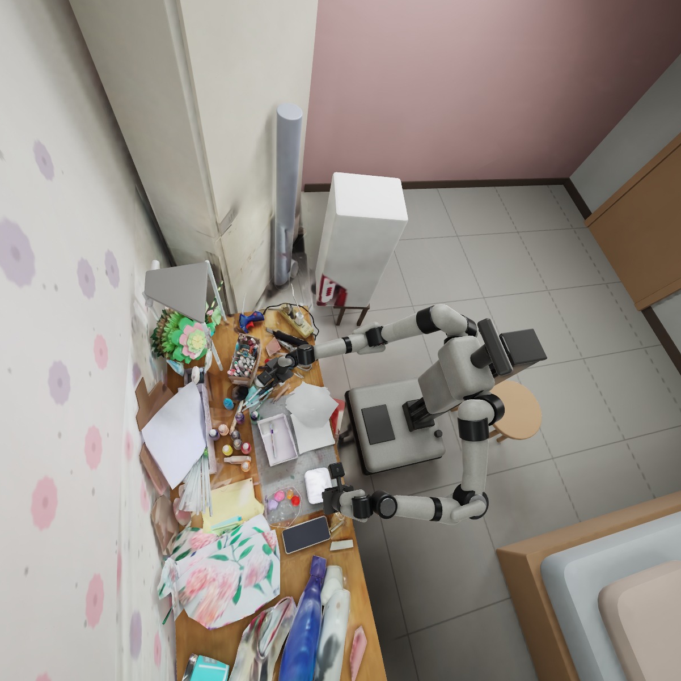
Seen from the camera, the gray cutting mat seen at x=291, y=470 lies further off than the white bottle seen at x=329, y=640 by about 0.27 meters.
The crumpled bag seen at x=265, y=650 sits 1.11 meters from the camera.
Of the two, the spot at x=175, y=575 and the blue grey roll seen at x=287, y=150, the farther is the blue grey roll seen at x=287, y=150.
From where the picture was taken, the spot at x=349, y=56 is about 2.07 meters away.
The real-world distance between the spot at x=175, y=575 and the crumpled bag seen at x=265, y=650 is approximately 0.35 meters.
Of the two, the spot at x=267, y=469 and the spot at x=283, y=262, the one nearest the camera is the spot at x=267, y=469.
